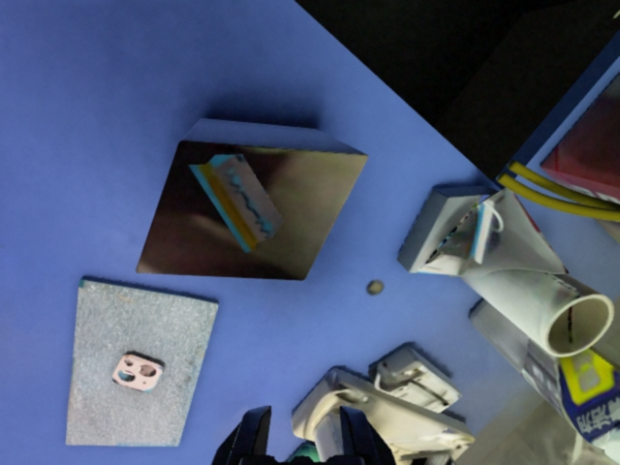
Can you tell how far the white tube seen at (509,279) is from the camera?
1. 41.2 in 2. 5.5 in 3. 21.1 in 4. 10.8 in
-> 4
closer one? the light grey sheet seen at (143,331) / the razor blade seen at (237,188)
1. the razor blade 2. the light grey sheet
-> 1
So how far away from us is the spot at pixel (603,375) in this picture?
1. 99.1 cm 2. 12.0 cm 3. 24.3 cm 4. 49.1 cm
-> 3
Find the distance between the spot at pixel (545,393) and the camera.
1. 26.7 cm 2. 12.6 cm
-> 1
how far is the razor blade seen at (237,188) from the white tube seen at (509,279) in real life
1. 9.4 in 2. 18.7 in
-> 1
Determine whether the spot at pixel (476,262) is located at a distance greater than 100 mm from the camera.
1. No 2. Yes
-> 2
